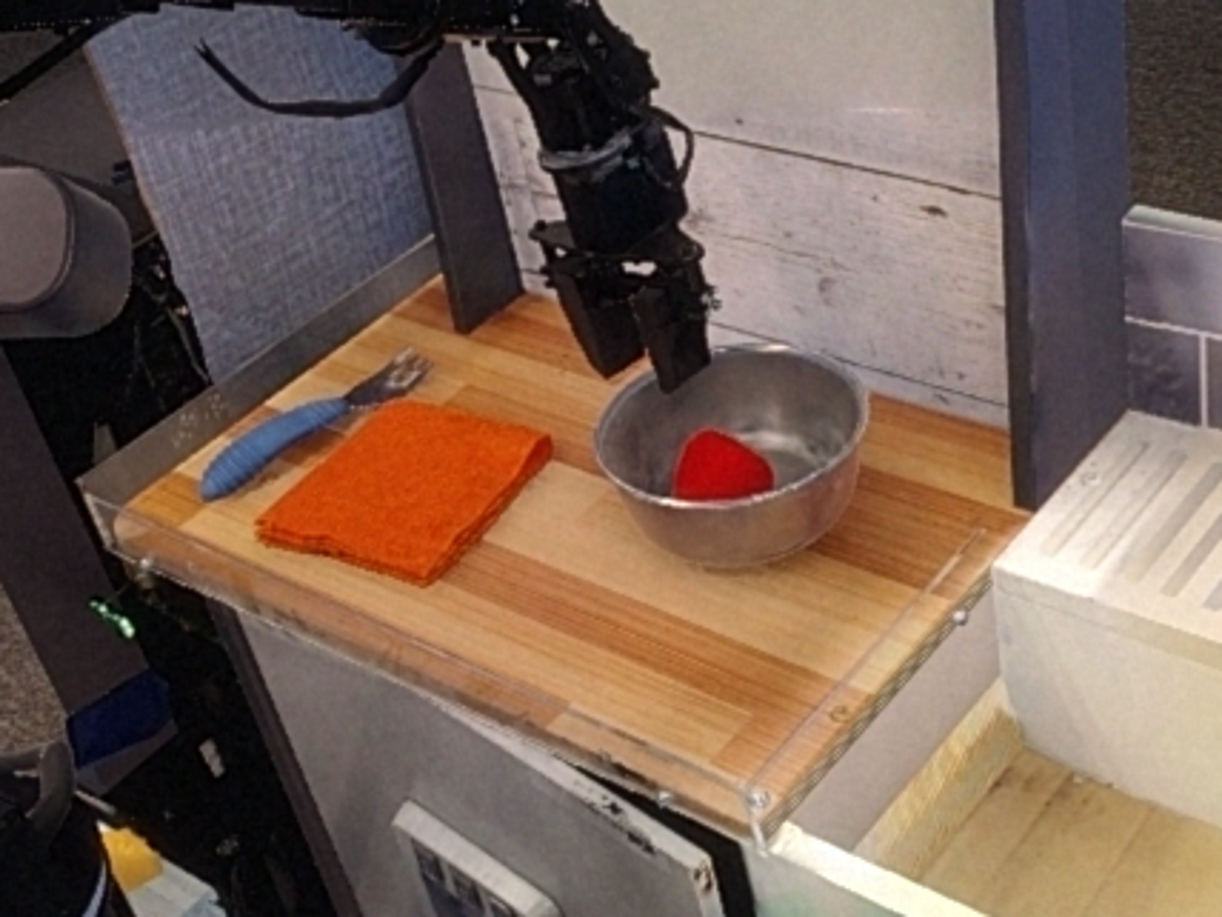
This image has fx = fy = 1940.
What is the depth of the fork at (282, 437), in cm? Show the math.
True size ≈ 12.6 cm
Edges: (200, 484), (416, 362)
Apparent size = √((416 - 200)² + (484 - 362)²) = 248 px
Depth = focal length × true size / apparent size = 1940 × 12.6 / 248 = 98.6 cm
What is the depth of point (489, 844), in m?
0.839
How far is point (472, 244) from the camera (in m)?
0.979
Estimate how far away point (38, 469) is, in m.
1.147
